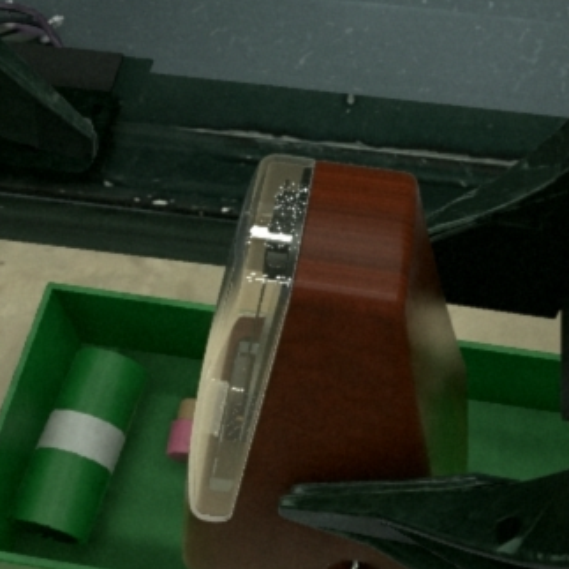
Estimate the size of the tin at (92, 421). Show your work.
True size ≈ 10.0 cm
Edge pixels: (43, 537), (121, 354)
Size in pixels = √((121 − 43)² + (537 − 354)²) = 199 px
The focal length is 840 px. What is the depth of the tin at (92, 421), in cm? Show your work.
Depth = focal length × true size / size in pixels = 840 × 10.0 / 199 = 42.2 cm
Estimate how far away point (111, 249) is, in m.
0.547
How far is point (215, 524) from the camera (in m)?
0.283
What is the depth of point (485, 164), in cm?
56.0
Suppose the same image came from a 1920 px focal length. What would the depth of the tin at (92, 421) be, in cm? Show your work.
Depth = focal length × true size / size in pixels = 1920 × 10.0 / 199 = 96.5 cm
